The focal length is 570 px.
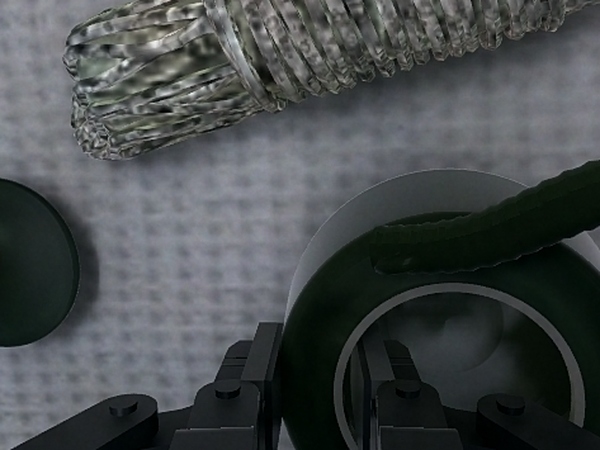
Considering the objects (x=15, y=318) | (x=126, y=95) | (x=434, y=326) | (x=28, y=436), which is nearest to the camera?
(x=126, y=95)

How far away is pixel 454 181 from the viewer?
0.494 feet

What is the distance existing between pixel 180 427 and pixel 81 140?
112mm

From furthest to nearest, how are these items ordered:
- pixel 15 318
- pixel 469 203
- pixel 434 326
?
pixel 15 318
pixel 434 326
pixel 469 203

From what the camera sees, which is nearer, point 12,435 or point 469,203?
point 469,203

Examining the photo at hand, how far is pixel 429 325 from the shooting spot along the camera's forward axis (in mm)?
183

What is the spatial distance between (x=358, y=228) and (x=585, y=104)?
0.298ft

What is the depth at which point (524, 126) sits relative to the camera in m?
0.18

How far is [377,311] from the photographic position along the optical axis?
13.2 centimetres

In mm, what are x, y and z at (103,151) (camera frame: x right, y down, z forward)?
(-63, -24, 186)

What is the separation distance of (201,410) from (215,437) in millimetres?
19

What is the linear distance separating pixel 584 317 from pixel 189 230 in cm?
13.1

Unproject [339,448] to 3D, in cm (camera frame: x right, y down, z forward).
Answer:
(1.0, 5.4, 14.1)

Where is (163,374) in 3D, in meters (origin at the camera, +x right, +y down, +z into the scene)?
(-0.051, 0.056, 0.218)

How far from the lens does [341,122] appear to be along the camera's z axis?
7.41 inches

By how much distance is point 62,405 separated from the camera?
0.750 feet

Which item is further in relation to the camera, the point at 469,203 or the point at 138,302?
the point at 138,302

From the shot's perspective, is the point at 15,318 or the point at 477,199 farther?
the point at 15,318

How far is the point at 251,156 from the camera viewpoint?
19.6cm

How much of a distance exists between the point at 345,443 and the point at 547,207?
74 mm

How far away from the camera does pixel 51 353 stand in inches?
8.85

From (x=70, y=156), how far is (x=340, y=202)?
0.10 metres

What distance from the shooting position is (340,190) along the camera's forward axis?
19.3 centimetres
